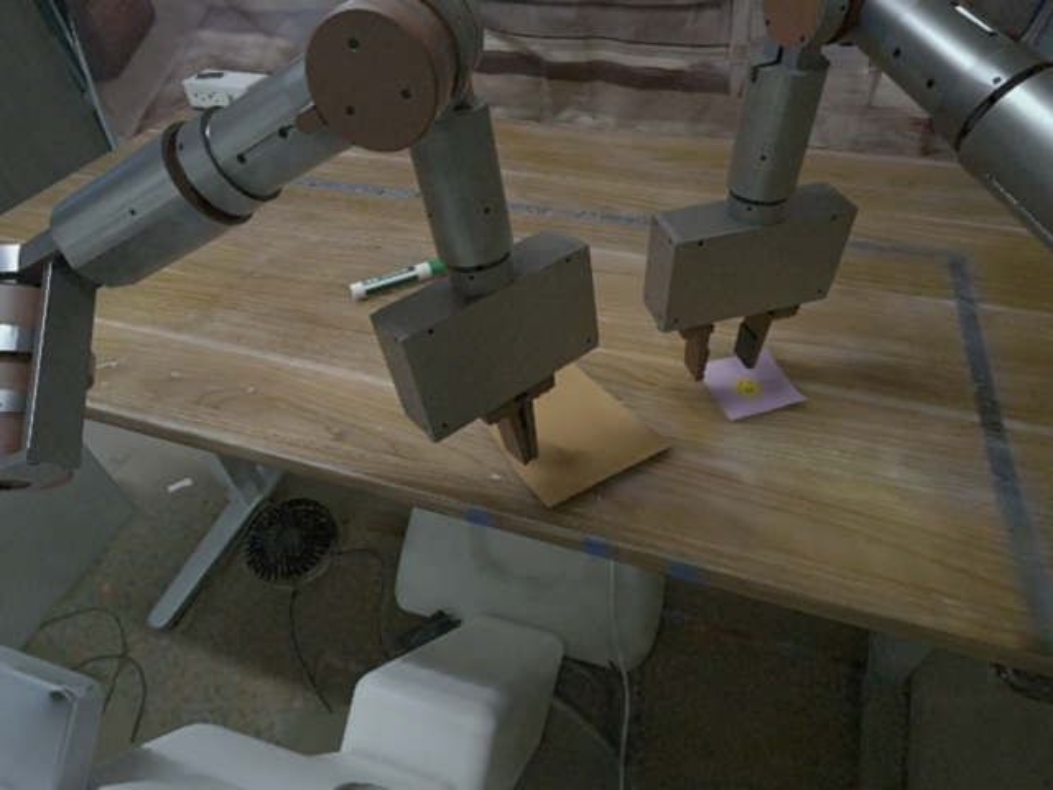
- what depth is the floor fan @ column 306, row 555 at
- Estimated at 141.8 cm.
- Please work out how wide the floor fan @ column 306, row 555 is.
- Maybe 21.8 cm.
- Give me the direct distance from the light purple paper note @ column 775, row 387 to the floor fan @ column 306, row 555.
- My estimate is 113.5 cm.
